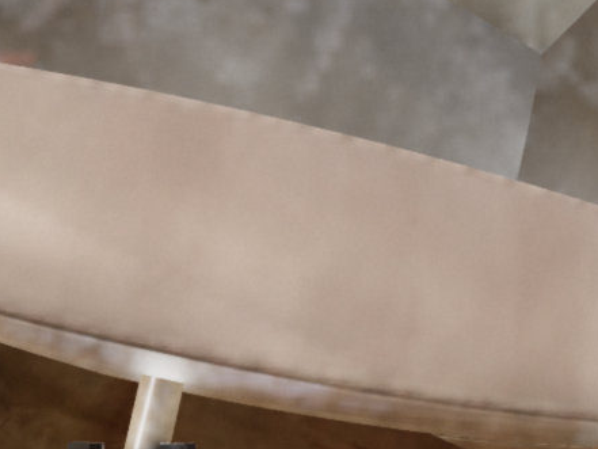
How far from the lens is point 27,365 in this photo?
69.6cm

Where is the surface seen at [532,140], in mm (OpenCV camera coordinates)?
(335, -114, 801)

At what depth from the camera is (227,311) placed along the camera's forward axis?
0.037 metres

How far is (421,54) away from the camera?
32.26 inches

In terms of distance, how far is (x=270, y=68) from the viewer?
754mm

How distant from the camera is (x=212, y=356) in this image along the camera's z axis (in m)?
0.037

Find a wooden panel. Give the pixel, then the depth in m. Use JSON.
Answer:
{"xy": [233, 255], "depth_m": 0.039}

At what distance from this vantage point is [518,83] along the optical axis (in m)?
0.852

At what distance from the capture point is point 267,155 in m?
0.041

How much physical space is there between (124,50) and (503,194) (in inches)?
29.19

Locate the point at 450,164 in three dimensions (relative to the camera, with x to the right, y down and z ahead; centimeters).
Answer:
(1.2, -0.4, 4.5)

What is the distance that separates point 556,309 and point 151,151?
0.108 ft

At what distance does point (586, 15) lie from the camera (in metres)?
0.758
